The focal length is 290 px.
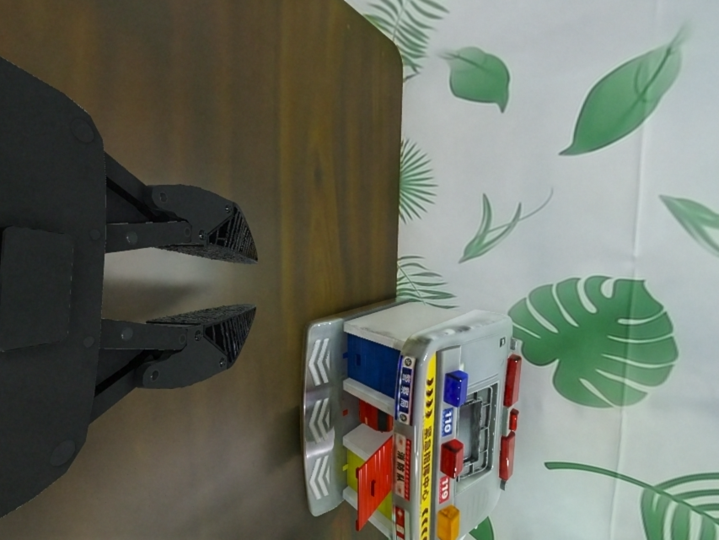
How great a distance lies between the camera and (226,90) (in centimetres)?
23.7

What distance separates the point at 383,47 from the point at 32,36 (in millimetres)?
336

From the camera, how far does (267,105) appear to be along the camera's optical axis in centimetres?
26.4

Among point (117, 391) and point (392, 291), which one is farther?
point (392, 291)

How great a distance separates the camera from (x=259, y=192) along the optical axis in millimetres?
266

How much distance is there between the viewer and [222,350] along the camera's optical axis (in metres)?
0.14

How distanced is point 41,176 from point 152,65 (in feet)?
0.68

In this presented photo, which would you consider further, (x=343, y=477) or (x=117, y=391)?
(x=343, y=477)

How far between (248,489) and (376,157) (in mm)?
393

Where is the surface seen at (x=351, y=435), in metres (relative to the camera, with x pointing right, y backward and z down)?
(-0.011, -0.351, 0.199)

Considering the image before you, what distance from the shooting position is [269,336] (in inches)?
11.27

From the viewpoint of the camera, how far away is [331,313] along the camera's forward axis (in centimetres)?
34.5

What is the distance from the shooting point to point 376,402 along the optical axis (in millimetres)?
307

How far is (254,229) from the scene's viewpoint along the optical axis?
26.6cm

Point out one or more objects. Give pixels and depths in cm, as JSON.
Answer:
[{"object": "grey toy garage", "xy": [452, 387], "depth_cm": 26.4}]

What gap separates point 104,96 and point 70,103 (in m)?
0.18

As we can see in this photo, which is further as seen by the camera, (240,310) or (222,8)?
(222,8)

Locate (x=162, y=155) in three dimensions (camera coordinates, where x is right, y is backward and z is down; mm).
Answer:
(-141, -209, -82)
